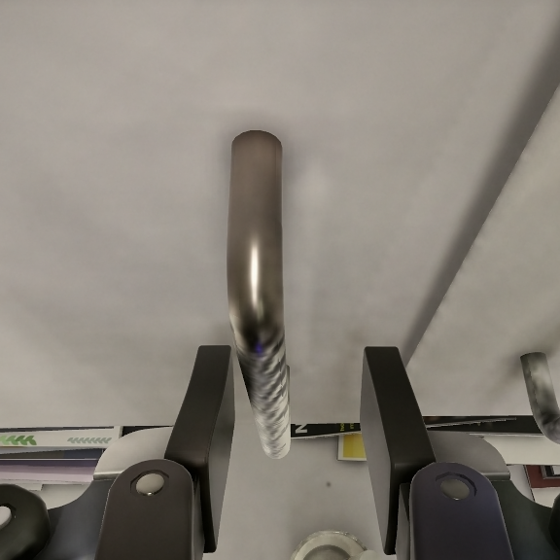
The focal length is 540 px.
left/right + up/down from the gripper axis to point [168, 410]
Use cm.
left by 5.1 centimeters, down by 6.4 centimeters

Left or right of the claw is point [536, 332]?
right

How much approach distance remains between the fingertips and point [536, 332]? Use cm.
about 3.4 centimeters

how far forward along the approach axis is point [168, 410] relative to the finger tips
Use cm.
about 7.4 centimeters

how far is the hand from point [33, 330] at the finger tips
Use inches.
about 2.9 inches

